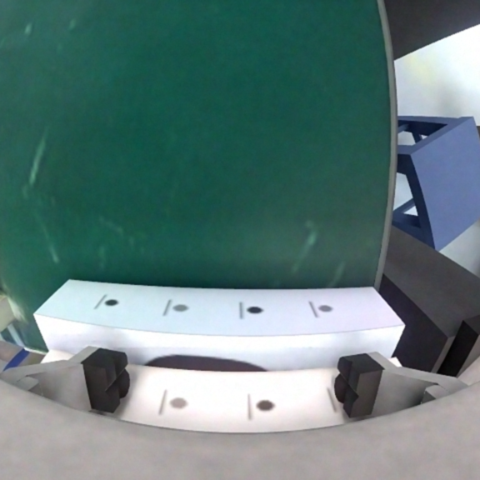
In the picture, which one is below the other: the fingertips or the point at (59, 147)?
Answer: The fingertips.
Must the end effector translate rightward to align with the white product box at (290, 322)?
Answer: Yes.
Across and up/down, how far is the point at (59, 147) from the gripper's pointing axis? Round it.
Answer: Left 8 centimeters / up 9 centimeters.
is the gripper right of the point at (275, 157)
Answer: No.
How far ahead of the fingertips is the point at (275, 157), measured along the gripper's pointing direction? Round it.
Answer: 2 centimeters.
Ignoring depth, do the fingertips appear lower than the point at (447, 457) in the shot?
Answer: No.
